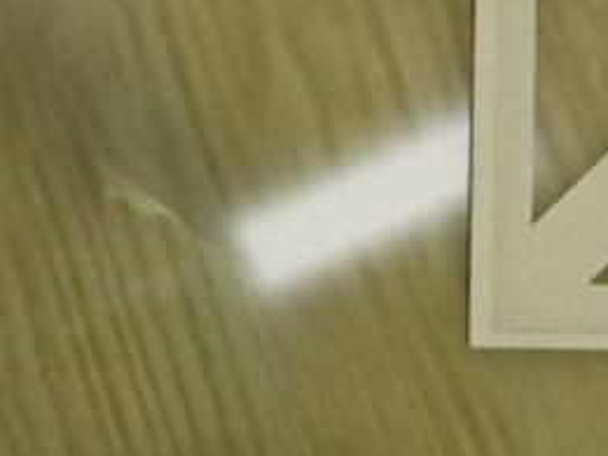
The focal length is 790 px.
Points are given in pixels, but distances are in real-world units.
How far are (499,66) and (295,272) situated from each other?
0.065 meters

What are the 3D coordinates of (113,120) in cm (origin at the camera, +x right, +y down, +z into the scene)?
(-4.4, -2.5, 18.1)

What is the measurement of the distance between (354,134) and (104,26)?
0.205 feet

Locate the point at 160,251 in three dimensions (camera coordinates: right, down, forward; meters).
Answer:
(-0.033, 0.005, 0.180)

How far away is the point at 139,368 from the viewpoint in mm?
179

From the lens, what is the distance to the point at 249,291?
18.0 cm

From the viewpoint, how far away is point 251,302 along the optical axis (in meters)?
0.180

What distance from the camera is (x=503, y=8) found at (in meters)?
0.180

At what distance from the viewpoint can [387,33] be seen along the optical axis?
18.2 cm

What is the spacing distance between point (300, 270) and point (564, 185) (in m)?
0.063

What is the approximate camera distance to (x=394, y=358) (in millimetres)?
180

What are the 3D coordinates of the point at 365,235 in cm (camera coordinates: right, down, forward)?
(1.4, 0.2, 18.1)

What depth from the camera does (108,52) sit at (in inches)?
7.16

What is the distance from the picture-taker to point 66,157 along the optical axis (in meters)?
0.181

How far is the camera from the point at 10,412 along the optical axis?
0.587 feet

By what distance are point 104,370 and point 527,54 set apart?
120 mm
